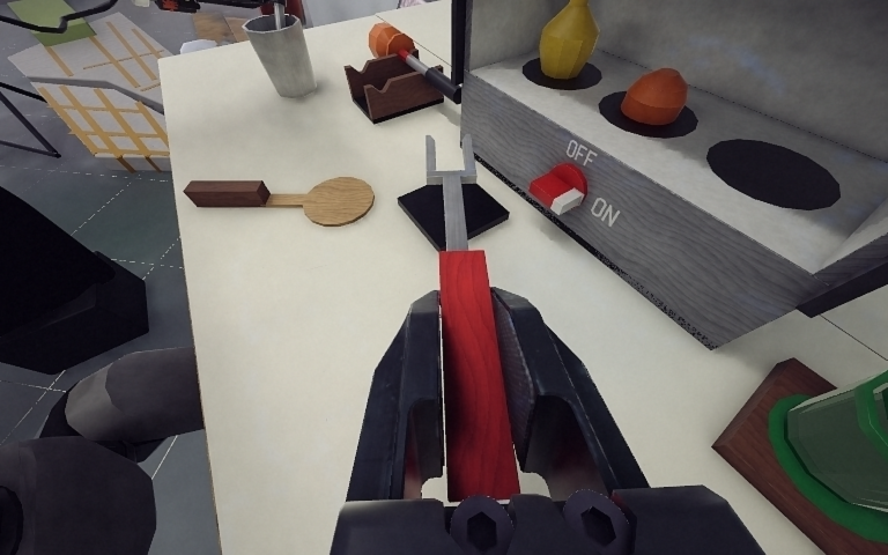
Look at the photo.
the orange faceted dome at column 639, row 102 vs the yellow vase at column 568, row 45 gripper proximity = orange faceted dome
forward distance from fingertips along the approach axis to the gray tapered container at column 286, row 45 (centimeters) = 38.1
jaw alignment to the gray tapered container at column 286, row 45 (centimeters) = left by 19.0; up by 11.4
lateral gap from the gripper to the paddle at column 324, row 198 (centimeters) = left by 11.8
the paddle at column 324, row 198 forward distance from tips along the approach axis (centimeters) = 20.6
